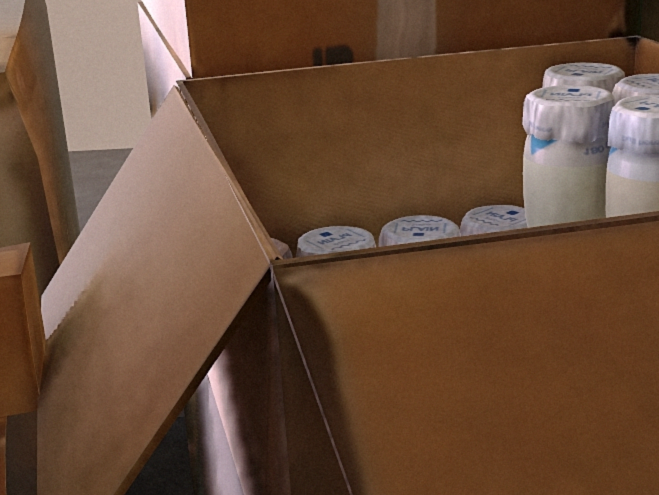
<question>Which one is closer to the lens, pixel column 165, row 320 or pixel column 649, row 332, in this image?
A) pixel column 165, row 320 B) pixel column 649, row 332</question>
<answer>B</answer>
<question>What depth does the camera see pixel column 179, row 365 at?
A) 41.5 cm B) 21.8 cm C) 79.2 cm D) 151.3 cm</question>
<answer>A</answer>
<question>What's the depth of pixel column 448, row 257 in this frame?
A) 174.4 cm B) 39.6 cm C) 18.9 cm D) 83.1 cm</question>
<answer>B</answer>
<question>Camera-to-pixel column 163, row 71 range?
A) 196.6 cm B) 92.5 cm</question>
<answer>B</answer>
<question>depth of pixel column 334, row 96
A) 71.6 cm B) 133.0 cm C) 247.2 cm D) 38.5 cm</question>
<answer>A</answer>
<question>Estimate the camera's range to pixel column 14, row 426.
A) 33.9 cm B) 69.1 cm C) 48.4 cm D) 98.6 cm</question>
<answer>D</answer>
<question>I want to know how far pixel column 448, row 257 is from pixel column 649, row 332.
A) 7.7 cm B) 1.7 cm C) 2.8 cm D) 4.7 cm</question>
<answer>A</answer>
